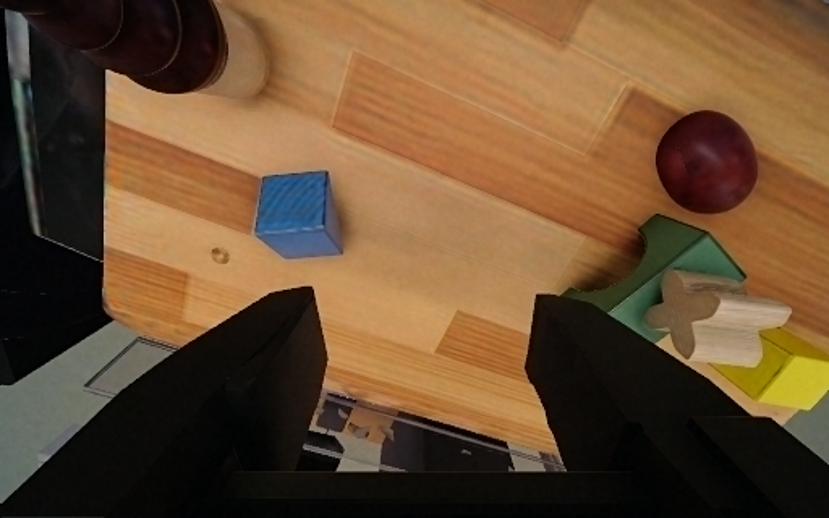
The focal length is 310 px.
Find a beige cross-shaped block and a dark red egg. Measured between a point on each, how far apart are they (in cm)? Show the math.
Beige cross-shaped block: at (701, 305), depth ~ 10.5 cm
Dark red egg: at (706, 172), depth ~ 12.2 cm
Gap across the image ~ 5.3 cm
Depth gap = 12.2 - 10.5 = 1.7 cm
Straight-line distance = sqrt(gap across the image**2 + depth gap**2) = sqrt(5.3**2 + 1.7**2) = 5.6 cm
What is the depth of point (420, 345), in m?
0.171
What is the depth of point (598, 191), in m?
0.139
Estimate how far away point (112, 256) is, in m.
0.151
